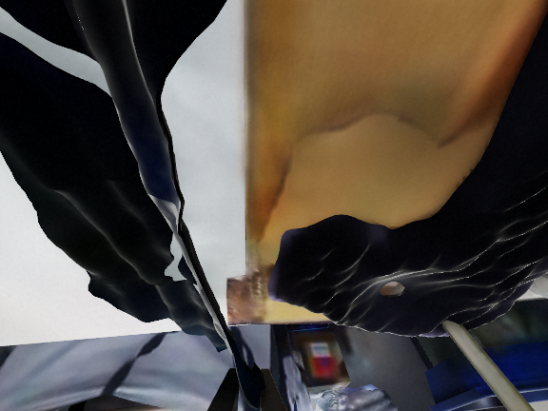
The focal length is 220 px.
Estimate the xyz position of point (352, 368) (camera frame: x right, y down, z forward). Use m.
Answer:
(0.450, 0.973, 1.370)

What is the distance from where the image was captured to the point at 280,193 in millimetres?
173

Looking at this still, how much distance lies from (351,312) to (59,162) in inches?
12.50

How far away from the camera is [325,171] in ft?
0.540

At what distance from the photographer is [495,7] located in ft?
0.378

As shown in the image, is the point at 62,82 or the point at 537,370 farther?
the point at 537,370

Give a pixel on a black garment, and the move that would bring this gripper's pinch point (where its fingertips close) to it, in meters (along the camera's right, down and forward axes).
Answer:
[131, 213], offset (-0.088, -0.067, 0.049)

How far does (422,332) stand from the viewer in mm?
305

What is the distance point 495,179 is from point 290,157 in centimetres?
14.2

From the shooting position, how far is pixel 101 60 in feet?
0.247

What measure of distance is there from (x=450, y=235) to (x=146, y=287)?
28.2 centimetres

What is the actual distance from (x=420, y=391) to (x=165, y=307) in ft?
5.612

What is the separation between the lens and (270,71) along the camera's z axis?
12.0 centimetres

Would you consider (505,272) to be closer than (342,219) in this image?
No

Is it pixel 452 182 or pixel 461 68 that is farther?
pixel 452 182

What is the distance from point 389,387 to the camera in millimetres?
1319

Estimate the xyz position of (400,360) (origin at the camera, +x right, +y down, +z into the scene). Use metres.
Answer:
(0.756, 0.950, 1.435)

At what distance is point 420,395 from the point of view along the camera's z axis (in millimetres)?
1309
